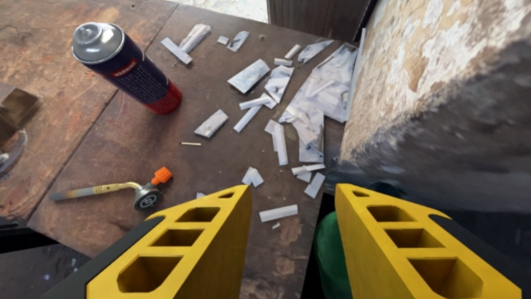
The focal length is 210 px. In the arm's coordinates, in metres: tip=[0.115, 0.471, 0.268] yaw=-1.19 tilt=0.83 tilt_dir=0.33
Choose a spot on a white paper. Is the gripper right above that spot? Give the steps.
White paper: at (246, 74)
Where the gripper would land: (285, 200)
Offset right in the image: about -0.076 m
Offset up in the image: about 0.234 m
Image right, in the arm's axes = (cos(yaw), sin(yaw)) = (cos(-1.19), sin(-1.19)) = (0.372, -0.928)
Image up, in the arm's axes = (-sin(yaw), cos(yaw)) = (0.928, 0.372)
Move = offset right * image right + offset up * image up = -0.076 * (0.372, -0.928) + 0.234 * (0.928, 0.372) = (0.189, 0.158) m
New position = tip + move = (0.115, 0.471) + (0.189, 0.158) = (0.304, 0.629) m
Distance to move = sqrt(0.189^2 + 0.158^2) = 0.246 m
Lined up (within 0.02 m)? 0.246 >= 0.02, so no
